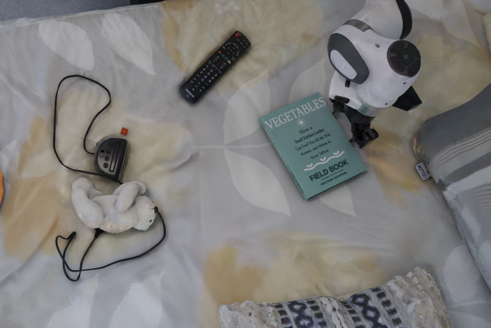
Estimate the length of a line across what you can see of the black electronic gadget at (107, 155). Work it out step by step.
Actual span ≈ 7.0 cm
Edges: (95, 153), (125, 160)
Span in pixels = √((125 - 95)² + (160 - 153)²) = 31 px
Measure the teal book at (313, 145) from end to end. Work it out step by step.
Actual span ≈ 21.8 cm
Edges: (289, 104), (336, 185)
Span in pixels = √((336 - 289)² + (185 - 104)²) = 94 px
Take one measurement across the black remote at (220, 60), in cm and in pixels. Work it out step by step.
Actual span ≈ 21.6 cm
Edges: (184, 98), (245, 36)
Span in pixels = √((245 - 184)² + (98 - 36)²) = 87 px
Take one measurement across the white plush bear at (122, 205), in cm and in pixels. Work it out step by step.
Actual span ≈ 18.0 cm
Edges: (73, 203), (158, 208)
Span in pixels = √((158 - 73)² + (208 - 203)²) = 85 px
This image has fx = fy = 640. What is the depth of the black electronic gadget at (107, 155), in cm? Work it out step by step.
Distance = focal length × actual span / span in pixels = 640 × 7.0 / 31 = 144.5 cm
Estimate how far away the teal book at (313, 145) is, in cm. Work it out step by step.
Distance = focal length × actual span / span in pixels = 640 × 21.8 / 94 = 148.4 cm
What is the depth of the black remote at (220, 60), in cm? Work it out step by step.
Distance = focal length × actual span / span in pixels = 640 × 21.6 / 87 = 158.9 cm
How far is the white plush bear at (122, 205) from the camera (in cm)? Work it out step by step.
Distance = focal length × actual span / span in pixels = 640 × 18.0 / 85 = 135.5 cm
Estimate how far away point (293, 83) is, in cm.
153.0
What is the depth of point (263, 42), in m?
1.54
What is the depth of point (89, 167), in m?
1.45
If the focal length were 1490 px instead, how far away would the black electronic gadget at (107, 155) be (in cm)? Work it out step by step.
Distance = focal length × actual span / span in pixels = 1490 × 7.0 / 31 = 336.5 cm
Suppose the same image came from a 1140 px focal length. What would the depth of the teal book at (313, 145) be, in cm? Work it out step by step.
Distance = focal length × actual span / span in pixels = 1140 × 21.8 / 94 = 264.4 cm
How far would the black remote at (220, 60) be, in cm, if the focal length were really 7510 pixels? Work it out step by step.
Distance = focal length × actual span / span in pixels = 7510 × 21.6 / 87 = 1864.6 cm
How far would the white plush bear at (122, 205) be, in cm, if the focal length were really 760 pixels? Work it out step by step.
Distance = focal length × actual span / span in pixels = 760 × 18.0 / 85 = 160.9 cm
